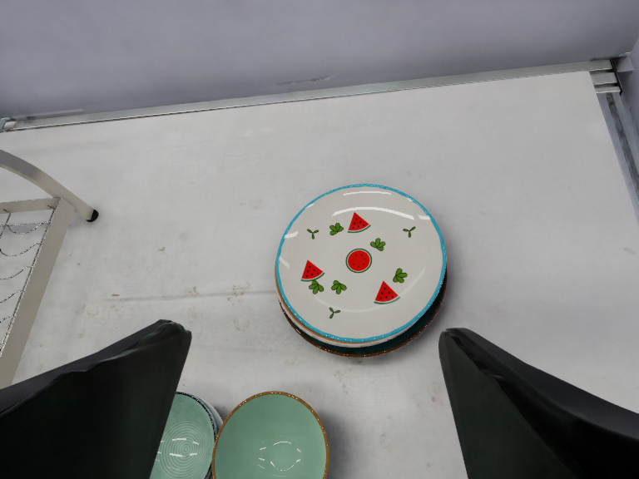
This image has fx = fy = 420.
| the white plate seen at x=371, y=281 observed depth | 512 mm |
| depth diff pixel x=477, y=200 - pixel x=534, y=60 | -100 mm |
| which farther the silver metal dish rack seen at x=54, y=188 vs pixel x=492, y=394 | The silver metal dish rack seen at x=54, y=188 |
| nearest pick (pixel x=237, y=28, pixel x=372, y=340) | Pixel x=372, y=340 |
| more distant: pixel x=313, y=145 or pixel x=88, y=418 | Pixel x=313, y=145 |
